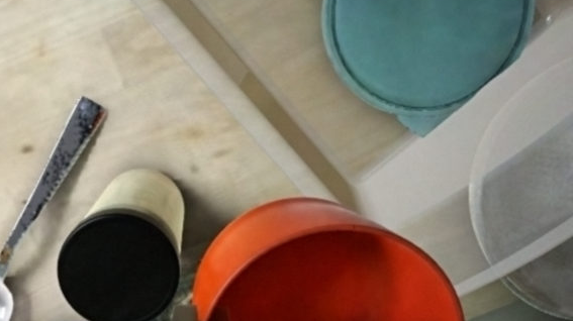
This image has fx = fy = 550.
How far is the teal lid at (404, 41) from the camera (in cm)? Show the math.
Real span ≈ 10.8 cm
Endpoints: (324, 41), (526, 41)
Span in pixels = 526 - 324 = 202 px
Depth = focal length · real span / span in pixels = 550 · 10.8 / 202 = 29.4 cm
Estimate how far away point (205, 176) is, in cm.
31.6
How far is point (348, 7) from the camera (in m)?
0.287
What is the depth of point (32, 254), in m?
0.325
